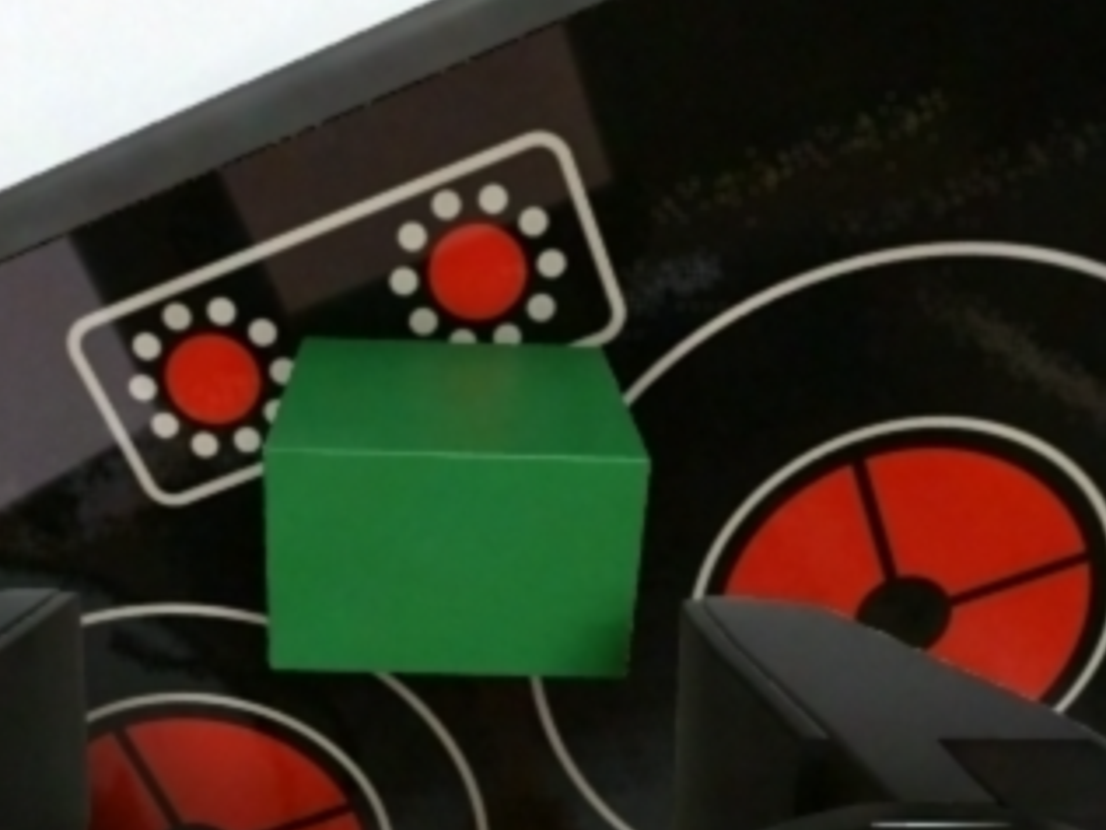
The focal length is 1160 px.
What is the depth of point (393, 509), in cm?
11.6
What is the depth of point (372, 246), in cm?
14.3
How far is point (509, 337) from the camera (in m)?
0.15
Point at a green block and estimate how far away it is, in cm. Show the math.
Location: (484, 548)
Endpoints: (262, 502), (643, 512)
Apparent size = √((643 − 262)² + (512 − 502)²) = 381 px
Actual size ≈ 3.8 cm
Distance = focal length × actual size ÷ apparent size = 1160 × 3.8 ÷ 381 = 11.6 cm
